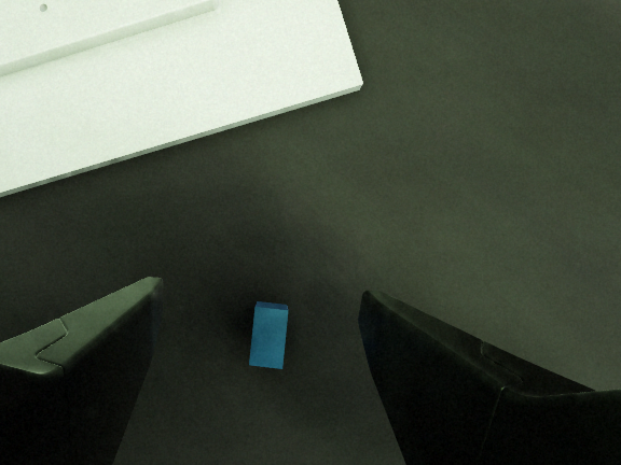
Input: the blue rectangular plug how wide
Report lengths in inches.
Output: Something like 0.5 inches.
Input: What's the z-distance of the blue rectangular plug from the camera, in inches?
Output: Looks like 5.8 inches.
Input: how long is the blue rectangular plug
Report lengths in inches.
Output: around 0.9 inches
